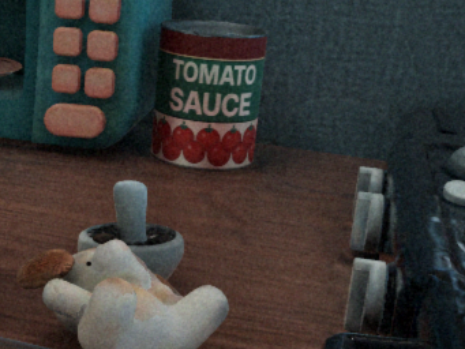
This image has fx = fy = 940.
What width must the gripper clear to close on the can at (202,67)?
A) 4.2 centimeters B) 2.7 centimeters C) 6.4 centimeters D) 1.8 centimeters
C) 6.4 centimeters
